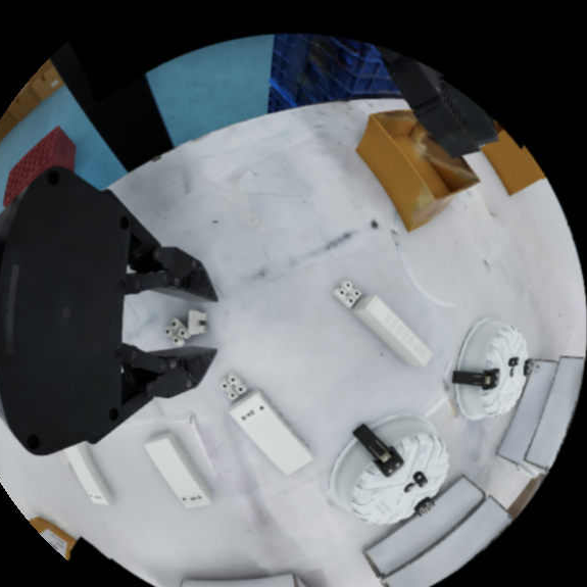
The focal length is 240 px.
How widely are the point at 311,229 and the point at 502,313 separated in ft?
1.144

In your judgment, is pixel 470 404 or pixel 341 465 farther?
pixel 470 404

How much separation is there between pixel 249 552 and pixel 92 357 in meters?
0.368

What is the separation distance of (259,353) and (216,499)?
197 millimetres

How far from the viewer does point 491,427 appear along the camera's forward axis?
0.255 meters

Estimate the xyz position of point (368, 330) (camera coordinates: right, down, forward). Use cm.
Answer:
(8.2, 4.0, 24.6)

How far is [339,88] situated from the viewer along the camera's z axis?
0.365m

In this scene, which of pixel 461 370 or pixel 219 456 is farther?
pixel 461 370

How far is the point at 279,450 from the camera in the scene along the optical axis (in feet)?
0.647

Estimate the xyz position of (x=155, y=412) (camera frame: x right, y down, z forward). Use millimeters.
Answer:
(-150, 129, 202)

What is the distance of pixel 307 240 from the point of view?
0.251m

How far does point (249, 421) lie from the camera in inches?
7.81

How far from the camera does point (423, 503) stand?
0.170 m

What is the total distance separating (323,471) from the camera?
216 millimetres

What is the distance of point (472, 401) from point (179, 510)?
0.413 m

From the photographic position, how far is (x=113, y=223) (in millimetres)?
62

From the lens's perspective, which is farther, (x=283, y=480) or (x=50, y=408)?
(x=283, y=480)

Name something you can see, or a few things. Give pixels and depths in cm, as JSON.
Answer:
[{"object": "small brown carton", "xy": [423, 170], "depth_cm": 29.2}, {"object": "white round light", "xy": [379, 470], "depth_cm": 17.7}, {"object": "led driver", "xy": [260, 418], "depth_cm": 20.0}, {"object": "closed box", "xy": [527, 416], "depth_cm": 23.3}]
